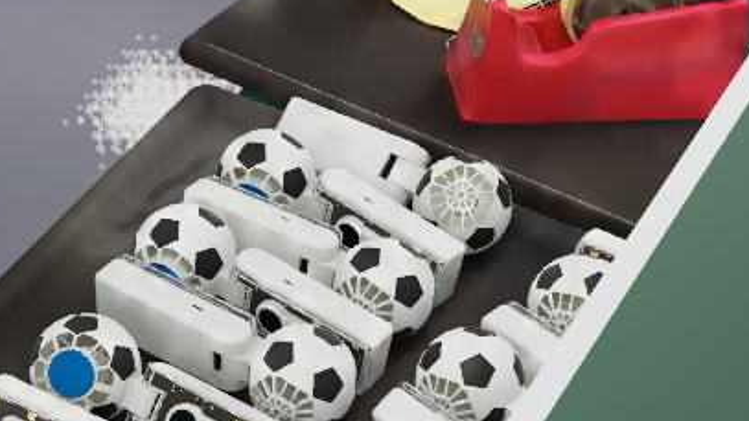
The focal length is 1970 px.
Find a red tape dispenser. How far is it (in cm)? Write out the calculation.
Location: (507, 41)
Edges: (450, 44), (746, 38)
Apparent size = √((746 − 450)² + (44 − 38)²) = 296 px
Actual size ≈ 20.9 cm
Distance from the camera = focal length × actual size ÷ apparent size = 1970 × 20.9 ÷ 296 = 139.1 cm
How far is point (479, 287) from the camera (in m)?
1.272
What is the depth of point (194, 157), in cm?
134.4
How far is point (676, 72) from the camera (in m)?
1.396
